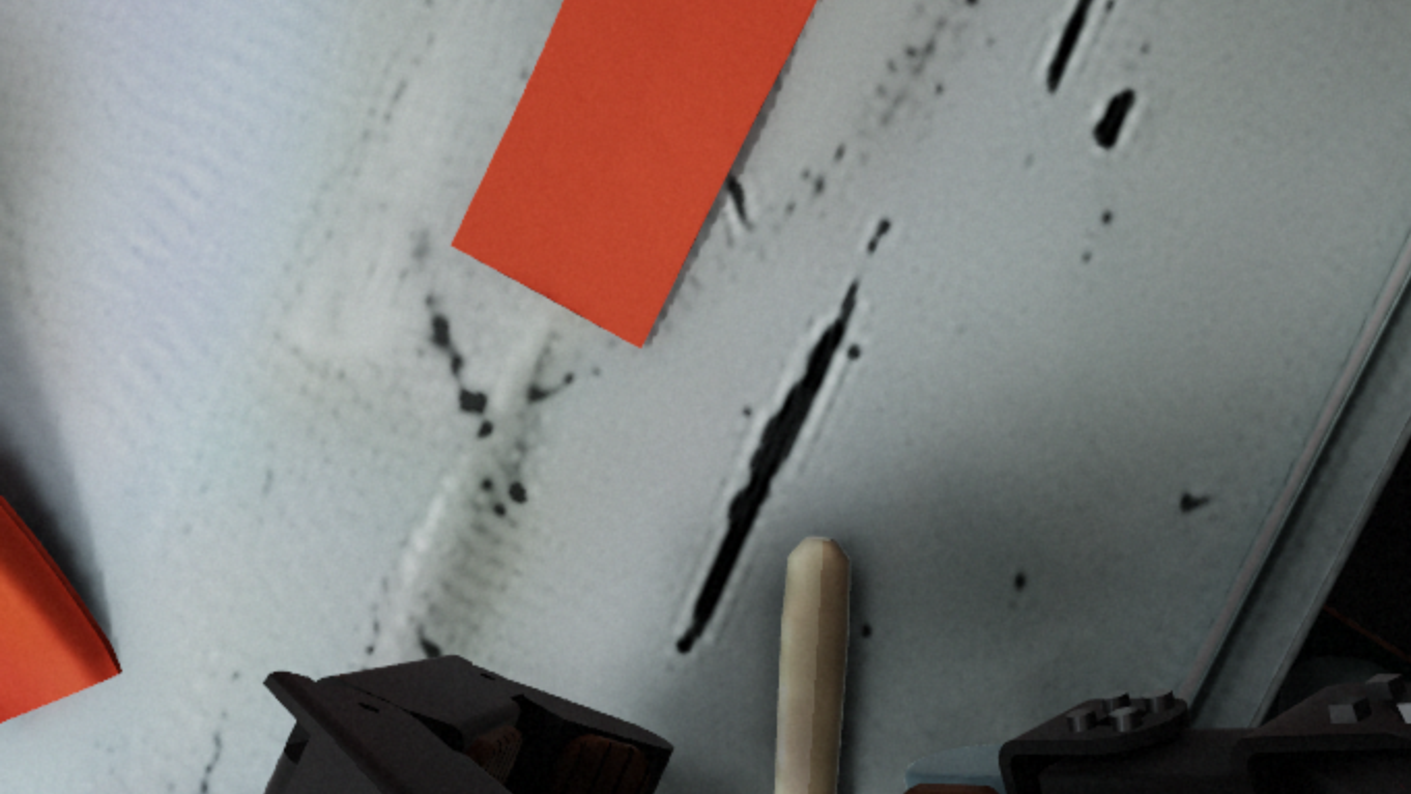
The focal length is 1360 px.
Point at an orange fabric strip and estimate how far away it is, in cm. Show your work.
Location: (591, 162)
Edge pixels: (542, 49), (739, 147)
Span in the image = sqrt((739 - 542)^2 + (147 - 49)^2) = 220 px
Physical span ≈ 3.5 cm
Distance = focal length * physical span / span in the image = 1360 * 3.5 / 220 = 21.6 cm
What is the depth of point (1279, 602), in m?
0.227
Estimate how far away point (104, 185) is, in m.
0.228
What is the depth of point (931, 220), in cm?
21.3
